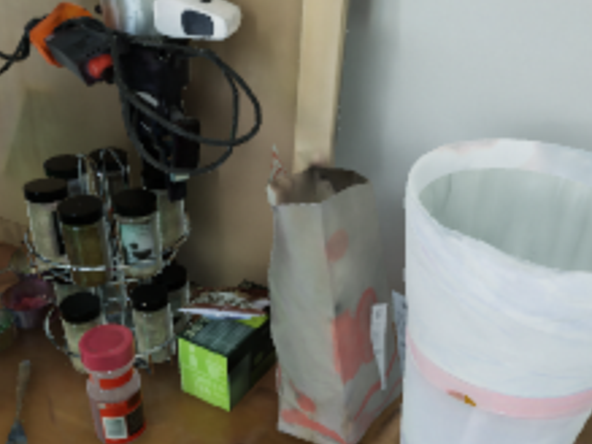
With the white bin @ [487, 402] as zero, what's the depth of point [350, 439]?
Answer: 143 mm behind.
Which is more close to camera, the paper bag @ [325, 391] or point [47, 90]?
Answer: The closer one is the paper bag @ [325, 391].
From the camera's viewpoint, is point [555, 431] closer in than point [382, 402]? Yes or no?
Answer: Yes.
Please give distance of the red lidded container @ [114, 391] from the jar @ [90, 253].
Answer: It comes to 144 mm.
